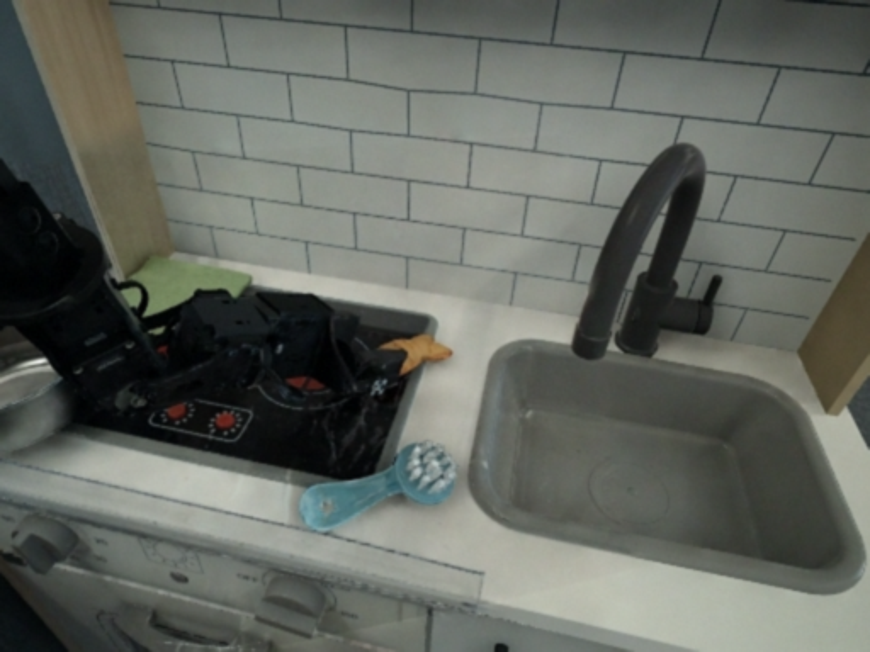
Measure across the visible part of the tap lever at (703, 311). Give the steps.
Actual size ~ 4.7 cm
Edge pixels: (698, 334), (712, 277)
Size in pixels = sqrt((712 - 698)**2 + (334 - 277)**2) = 59 px
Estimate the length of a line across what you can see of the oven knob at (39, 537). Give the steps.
Actual size ~ 4.0 cm
Edge pixels: (21, 519), (63, 561)
Size in pixels = sqrt((63 - 21)**2 + (561 - 519)**2) = 59 px
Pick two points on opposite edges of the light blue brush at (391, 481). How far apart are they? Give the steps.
Actual size ~ 9.9 cm
Edge pixels: (299, 504), (458, 465)
Size in pixels = sqrt((458 - 299)**2 + (504 - 465)**2) = 164 px
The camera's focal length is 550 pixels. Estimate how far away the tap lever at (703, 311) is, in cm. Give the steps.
Distance = focal length * actual size / size in pixels = 550 * 4.7 / 59 = 43.8 cm
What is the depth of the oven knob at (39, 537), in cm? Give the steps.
Distance = focal length * actual size / size in pixels = 550 * 4.0 / 59 = 37.3 cm
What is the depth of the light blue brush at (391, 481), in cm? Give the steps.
Distance = focal length * actual size / size in pixels = 550 * 9.9 / 164 = 33.2 cm
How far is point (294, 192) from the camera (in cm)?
49.3
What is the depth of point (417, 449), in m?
0.341
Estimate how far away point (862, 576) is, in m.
0.322
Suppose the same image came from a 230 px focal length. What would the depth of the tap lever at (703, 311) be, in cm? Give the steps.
Distance = focal length * actual size / size in pixels = 230 * 4.7 / 59 = 18.3 cm
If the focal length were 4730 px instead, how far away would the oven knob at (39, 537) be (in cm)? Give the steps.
Distance = focal length * actual size / size in pixels = 4730 * 4.0 / 59 = 320.7 cm
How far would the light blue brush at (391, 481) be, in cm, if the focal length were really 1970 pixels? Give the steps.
Distance = focal length * actual size / size in pixels = 1970 * 9.9 / 164 = 118.9 cm
